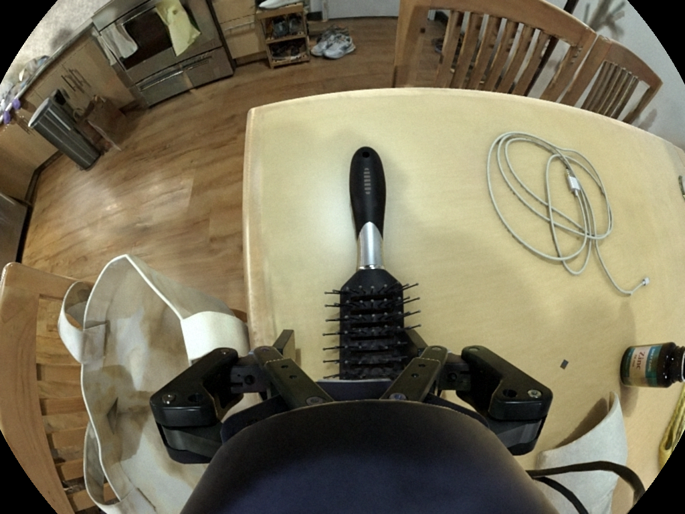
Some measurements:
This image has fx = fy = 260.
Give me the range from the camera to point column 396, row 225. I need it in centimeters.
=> Somewhere near 21.0 centimeters.
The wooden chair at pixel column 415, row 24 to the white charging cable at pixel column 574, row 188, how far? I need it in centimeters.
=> Estimated: 34.0 centimeters.
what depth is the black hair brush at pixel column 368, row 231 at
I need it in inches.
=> About 7.4 inches.
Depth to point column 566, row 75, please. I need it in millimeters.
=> Approximately 351 millimeters.
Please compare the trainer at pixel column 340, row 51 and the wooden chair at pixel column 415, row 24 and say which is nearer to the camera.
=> The wooden chair is closer to the camera.
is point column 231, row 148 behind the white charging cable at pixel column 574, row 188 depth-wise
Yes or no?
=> Yes.
